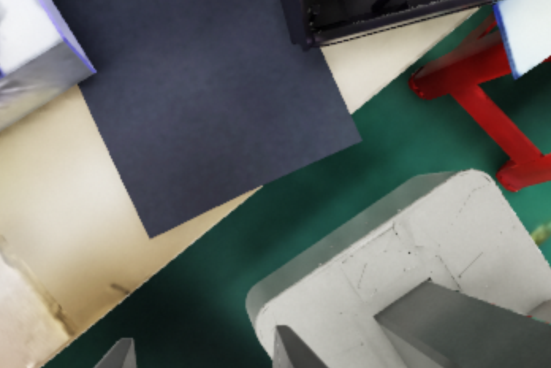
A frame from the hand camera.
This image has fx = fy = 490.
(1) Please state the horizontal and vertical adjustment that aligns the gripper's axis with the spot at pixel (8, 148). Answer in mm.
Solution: left by 138, down by 42
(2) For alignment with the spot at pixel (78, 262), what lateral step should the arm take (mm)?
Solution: left by 90
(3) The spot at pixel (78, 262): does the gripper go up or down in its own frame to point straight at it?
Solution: down
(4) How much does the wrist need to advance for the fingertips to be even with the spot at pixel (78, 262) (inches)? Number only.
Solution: 8.2
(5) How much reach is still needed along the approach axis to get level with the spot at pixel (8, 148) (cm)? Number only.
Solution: 24.4
